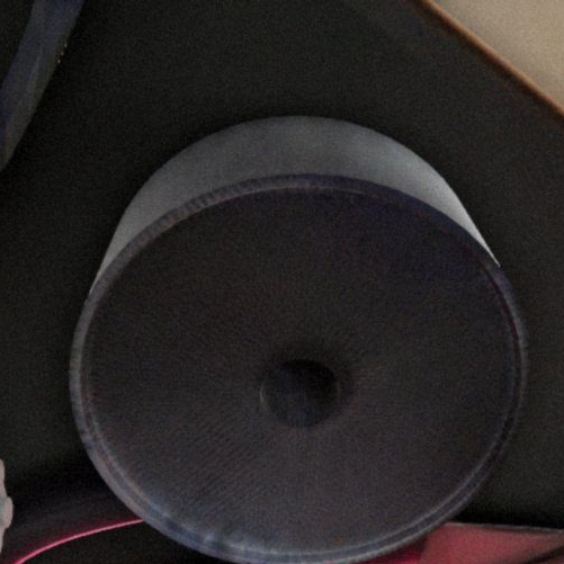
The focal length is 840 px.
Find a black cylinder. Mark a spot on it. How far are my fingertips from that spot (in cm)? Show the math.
Where the fingertips would meet: pixel (297, 417), depth ~ 8.9 cm
Black cylinder: pixel (330, 327), depth ~ 9.0 cm
Ahead = object depth - fingertip depth = 9.0 - 8.9 = 0.1 cm
Right of the fingertips ~ 0.4 cm
Down from the fingertips ~ -1.0 cm
Distance = sqrt(ahead**2 + right**2 + down**2) = sqrt(0.1**2 + 0.4**2 + (-1.0)**2) = 1.1 cm
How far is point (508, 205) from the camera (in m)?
0.107
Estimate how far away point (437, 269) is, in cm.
8.7
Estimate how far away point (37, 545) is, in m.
0.122
